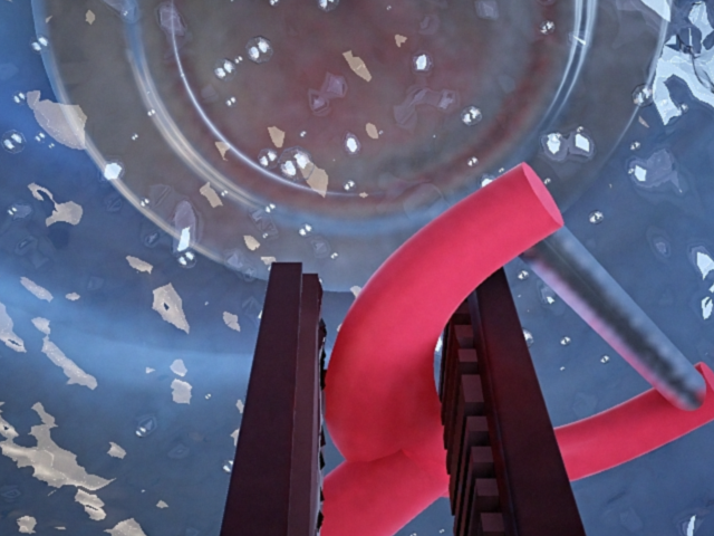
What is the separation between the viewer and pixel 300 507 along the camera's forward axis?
3.43 inches

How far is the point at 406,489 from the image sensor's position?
0.412 feet

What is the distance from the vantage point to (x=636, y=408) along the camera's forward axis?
137 millimetres

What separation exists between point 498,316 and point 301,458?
30 millimetres

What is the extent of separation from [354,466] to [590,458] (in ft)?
0.123

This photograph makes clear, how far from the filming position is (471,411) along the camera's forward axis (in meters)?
0.099

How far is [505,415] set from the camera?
0.095m

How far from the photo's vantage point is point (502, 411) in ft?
0.314

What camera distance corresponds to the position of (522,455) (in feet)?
0.300

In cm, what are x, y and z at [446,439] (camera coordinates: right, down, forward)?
(1.1, 2.2, 11.7)

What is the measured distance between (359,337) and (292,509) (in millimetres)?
24

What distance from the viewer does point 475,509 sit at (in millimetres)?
91

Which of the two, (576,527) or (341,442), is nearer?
(576,527)

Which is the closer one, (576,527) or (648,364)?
(576,527)

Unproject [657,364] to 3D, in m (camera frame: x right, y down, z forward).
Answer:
(0.039, 0.013, 0.121)
